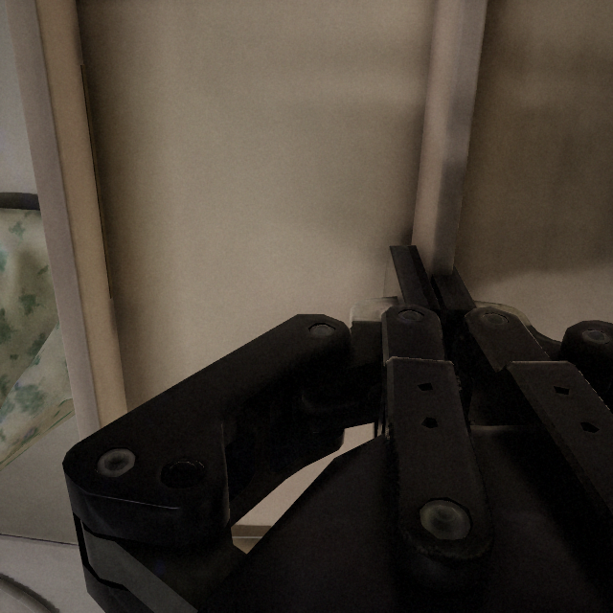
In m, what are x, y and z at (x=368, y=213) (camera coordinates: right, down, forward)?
(0.017, -0.025, 0.167)

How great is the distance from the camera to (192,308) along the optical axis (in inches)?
7.04

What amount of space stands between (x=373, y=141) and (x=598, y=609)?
0.387ft

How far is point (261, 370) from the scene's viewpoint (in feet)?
0.350

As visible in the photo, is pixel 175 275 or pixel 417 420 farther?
pixel 175 275

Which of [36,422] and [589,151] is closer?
[589,151]

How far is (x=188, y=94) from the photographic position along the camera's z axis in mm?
153

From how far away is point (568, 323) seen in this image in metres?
0.184

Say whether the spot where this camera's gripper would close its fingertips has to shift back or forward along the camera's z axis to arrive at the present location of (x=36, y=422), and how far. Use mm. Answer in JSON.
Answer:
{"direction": "forward", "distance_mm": 108}

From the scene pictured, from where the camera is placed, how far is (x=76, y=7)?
0.470 feet

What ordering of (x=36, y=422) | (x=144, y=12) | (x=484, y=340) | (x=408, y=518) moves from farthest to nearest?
(x=36, y=422)
(x=144, y=12)
(x=484, y=340)
(x=408, y=518)

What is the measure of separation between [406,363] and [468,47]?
6.8 centimetres

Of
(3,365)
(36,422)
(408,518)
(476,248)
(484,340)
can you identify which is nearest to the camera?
(408,518)

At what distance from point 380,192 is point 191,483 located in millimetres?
104

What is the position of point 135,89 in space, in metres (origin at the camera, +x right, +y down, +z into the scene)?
(-0.042, -0.053, 0.152)

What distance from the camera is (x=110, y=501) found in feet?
0.268

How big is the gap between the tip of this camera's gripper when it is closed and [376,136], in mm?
39

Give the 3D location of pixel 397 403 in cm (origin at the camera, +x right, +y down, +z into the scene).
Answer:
(1.3, 1.4, 9.3)

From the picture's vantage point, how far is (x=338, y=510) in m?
0.083

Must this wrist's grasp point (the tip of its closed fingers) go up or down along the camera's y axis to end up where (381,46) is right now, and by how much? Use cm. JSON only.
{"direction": "up", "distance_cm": 5.5}

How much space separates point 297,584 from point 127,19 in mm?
129

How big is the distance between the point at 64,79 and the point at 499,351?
0.354ft

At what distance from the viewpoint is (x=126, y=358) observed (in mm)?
186

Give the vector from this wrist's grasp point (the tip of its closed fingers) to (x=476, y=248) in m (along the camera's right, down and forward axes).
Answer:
(0.018, -0.009, 0.002)

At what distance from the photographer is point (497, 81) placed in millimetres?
153

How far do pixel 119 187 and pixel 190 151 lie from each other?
0.021m

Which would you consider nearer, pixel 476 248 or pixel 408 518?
pixel 408 518
